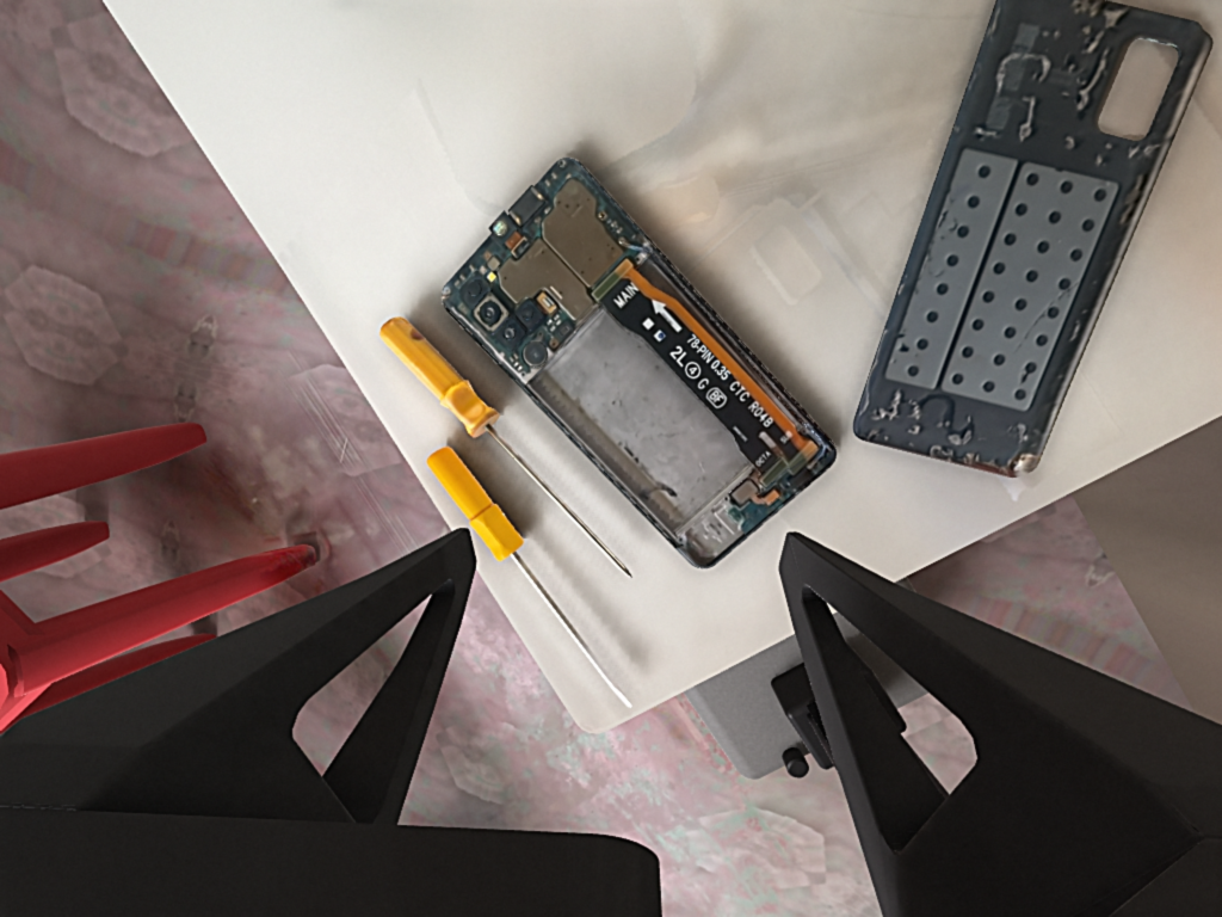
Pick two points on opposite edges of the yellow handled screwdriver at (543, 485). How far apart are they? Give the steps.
Real size ~ 13.7 cm
Edge pixels: (386, 321), (631, 577)
Apparent size = sqrt((631 - 386)**2 + (577 - 321)**2) = 354 px
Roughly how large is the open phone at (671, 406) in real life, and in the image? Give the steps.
Real size ~ 15.5 cm
Edge pixels: (496, 218), (773, 515)
Apparent size = sqrt((773 - 496)**2 + (515 - 218)**2) = 406 px
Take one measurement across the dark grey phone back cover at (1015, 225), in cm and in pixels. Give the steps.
Real size ~ 7.2 cm
Edge pixels: (929, 196), (1121, 262)
Apparent size = sqrt((1121 - 929)**2 + (262 - 196)**2) = 203 px
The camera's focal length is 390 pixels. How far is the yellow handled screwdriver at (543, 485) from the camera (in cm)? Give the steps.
Depth = focal length * real size / apparent size = 390 * 13.7 / 354 = 15.1 cm
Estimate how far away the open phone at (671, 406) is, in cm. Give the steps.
Depth = focal length * real size / apparent size = 390 * 15.5 / 406 = 14.9 cm
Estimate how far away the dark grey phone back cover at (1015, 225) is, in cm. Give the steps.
Depth = focal length * real size / apparent size = 390 * 7.2 / 203 = 13.8 cm
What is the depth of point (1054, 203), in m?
0.141
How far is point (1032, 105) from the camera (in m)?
0.138
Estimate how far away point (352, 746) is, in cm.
8.3
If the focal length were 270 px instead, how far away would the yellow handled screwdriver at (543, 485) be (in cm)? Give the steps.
Depth = focal length * real size / apparent size = 270 * 13.7 / 354 = 10.4 cm
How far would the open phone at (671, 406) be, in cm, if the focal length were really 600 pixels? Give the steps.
Depth = focal length * real size / apparent size = 600 * 15.5 / 406 = 22.9 cm
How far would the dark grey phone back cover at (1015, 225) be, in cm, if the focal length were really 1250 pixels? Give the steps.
Depth = focal length * real size / apparent size = 1250 * 7.2 / 203 = 44.3 cm
